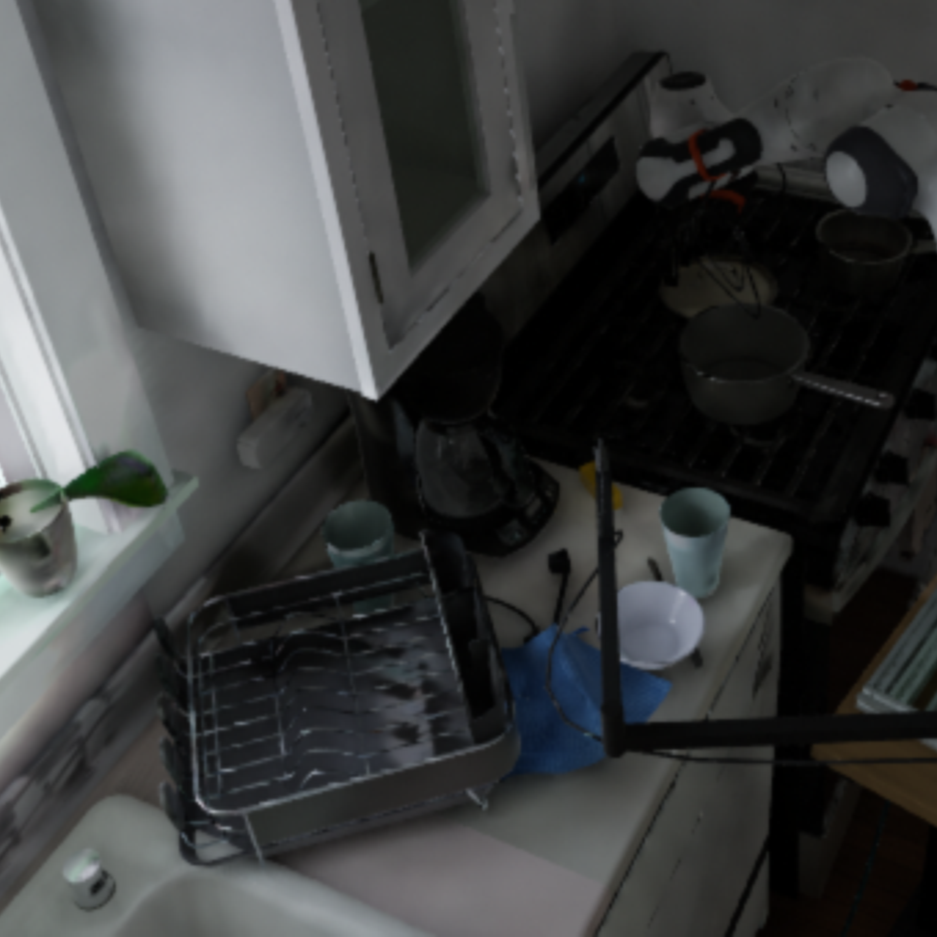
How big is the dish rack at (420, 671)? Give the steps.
True size ~ 39.0 cm
Edge pixels: (159, 753), (501, 656)
Size in the image = sqrt((501 - 159)**2 + (753 - 656)**2) = 355 px
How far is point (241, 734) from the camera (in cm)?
173.0
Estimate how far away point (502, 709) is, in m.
1.57
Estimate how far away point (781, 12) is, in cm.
250.7
